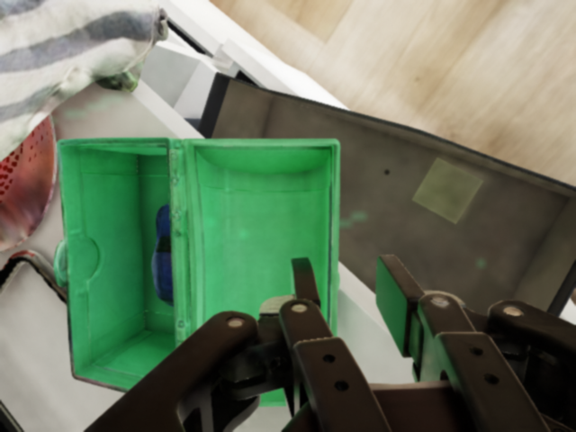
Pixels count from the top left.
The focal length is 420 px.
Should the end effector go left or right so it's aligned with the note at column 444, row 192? right
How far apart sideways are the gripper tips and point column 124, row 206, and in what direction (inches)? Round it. 5 in left
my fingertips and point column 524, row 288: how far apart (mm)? 278 mm
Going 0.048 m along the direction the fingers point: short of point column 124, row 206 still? yes
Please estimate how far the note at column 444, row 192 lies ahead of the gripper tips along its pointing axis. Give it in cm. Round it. 23 cm
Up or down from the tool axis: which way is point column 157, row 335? down
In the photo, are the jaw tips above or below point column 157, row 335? above
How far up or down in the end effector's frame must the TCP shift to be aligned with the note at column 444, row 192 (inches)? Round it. 1 in down
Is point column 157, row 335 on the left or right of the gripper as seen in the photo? left
